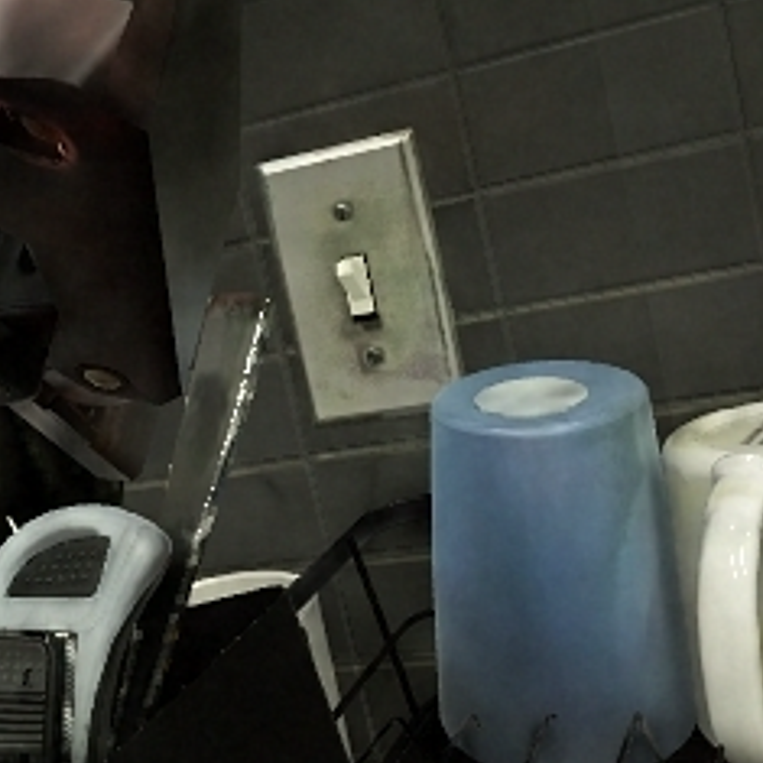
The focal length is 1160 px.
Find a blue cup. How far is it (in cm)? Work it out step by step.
Location: (592, 527)
Edges: (435, 588), (674, 557)
Apparent span = sqrt((674 - 435)**2 + (588 - 557)**2) = 241 px
Actual span ~ 7.8 cm
Distance from the camera = focal length * actual span / apparent span = 1160 * 7.8 / 241 = 37.5 cm
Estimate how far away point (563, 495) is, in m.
0.358
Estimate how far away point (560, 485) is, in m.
0.357
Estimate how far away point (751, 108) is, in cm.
41.7
